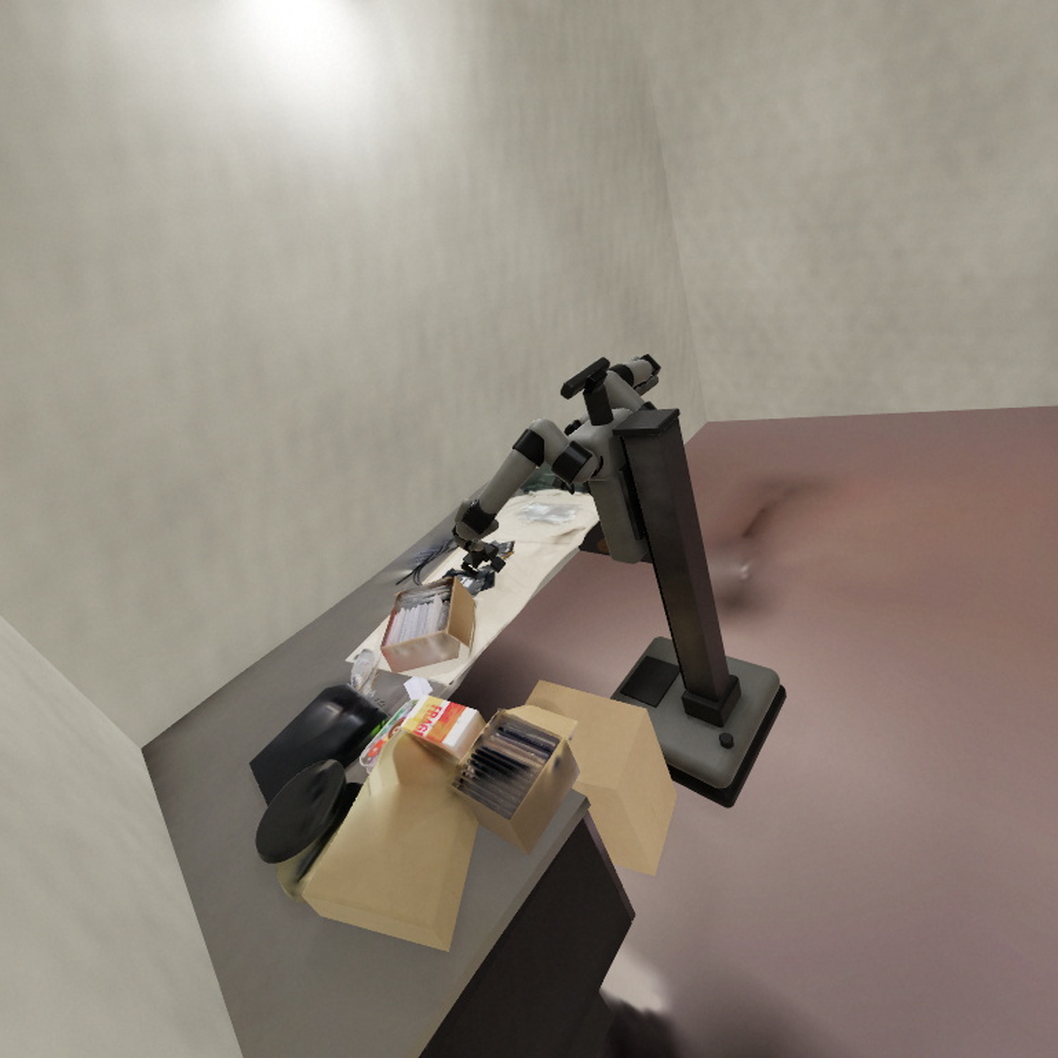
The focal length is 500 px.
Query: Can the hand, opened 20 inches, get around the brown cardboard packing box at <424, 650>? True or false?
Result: true
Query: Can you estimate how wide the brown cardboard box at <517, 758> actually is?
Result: 8.3 inches
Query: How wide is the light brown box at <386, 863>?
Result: Something like 10.5 inches.
